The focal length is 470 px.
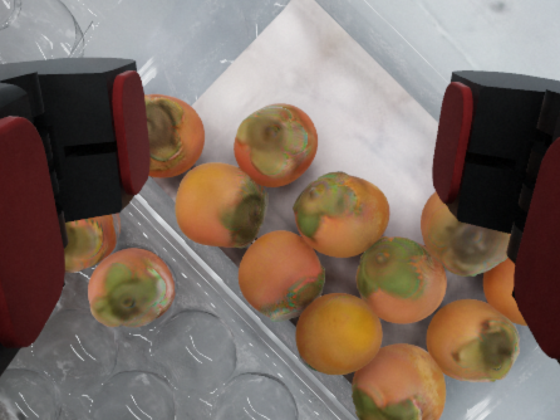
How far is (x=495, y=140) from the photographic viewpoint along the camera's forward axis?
123 mm

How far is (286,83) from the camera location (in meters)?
0.256

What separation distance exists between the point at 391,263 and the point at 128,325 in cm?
12.7

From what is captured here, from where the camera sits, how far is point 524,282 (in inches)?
3.43

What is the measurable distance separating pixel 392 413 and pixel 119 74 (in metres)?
0.171

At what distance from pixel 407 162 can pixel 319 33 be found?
0.270 ft

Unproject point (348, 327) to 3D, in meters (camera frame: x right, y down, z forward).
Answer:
(0.031, 0.052, 0.207)

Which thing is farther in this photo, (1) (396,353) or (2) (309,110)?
(2) (309,110)

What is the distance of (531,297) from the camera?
83mm

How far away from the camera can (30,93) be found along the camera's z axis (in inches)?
4.06

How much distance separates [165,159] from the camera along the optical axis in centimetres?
22.4

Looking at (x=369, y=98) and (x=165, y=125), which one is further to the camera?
(x=369, y=98)

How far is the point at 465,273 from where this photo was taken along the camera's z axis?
0.207m

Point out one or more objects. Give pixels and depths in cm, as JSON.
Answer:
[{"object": "reddish-orange persimmon", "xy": [270, 154], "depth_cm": 21.4}, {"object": "orange persimmon", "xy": [404, 283], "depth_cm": 20.2}]

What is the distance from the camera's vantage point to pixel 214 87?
0.261 meters

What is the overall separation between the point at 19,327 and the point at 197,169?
0.160 metres

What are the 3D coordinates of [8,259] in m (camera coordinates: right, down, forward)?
(-0.039, 0.007, 0.070)
